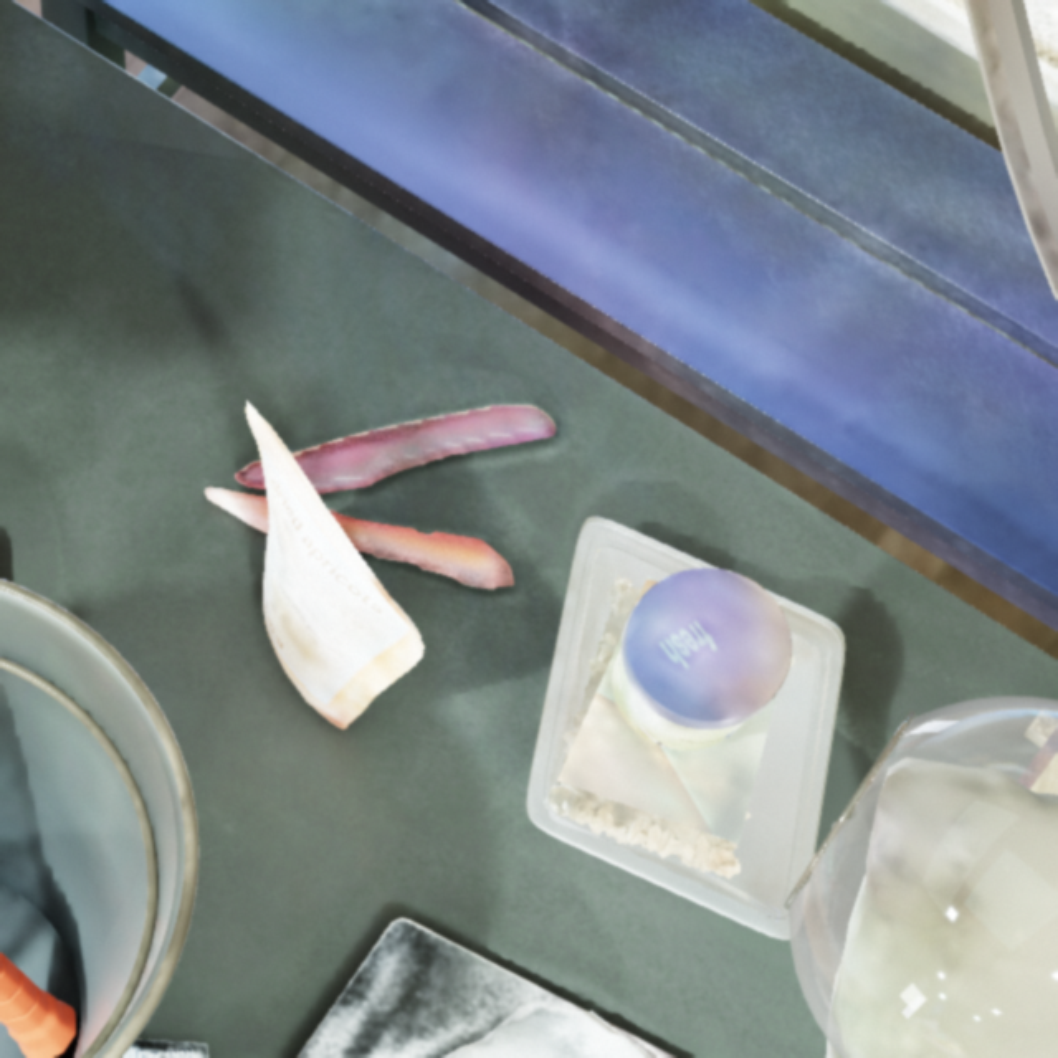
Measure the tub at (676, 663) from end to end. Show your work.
Real span ≈ 8.8 cm
Endpoints: (621, 648), (791, 648)
Span in pixels = 791 - 621 = 170 px
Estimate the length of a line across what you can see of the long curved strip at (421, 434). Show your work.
Real span ≈ 2.6 cm
Endpoints: (418, 419), (429, 461)
Span in pixels = sqrt((429 - 418)^2 + (461 - 419)^2) = 43 px
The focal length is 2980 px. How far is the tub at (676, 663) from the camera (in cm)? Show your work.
Depth = focal length * real span / span in pixels = 2980 * 8.8 / 170 = 154.3 cm
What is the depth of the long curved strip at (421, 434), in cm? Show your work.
Depth = focal length * real span / span in pixels = 2980 * 2.6 / 43 = 180.2 cm
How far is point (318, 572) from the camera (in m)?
1.521
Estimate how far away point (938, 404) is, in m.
2.101
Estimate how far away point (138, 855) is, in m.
1.391
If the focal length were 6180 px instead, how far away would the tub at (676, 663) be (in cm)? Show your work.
Depth = focal length * real span / span in pixels = 6180 * 8.8 / 170 = 319.9 cm
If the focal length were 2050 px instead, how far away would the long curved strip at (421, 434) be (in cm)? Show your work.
Depth = focal length * real span / span in pixels = 2050 * 2.6 / 43 = 124.0 cm
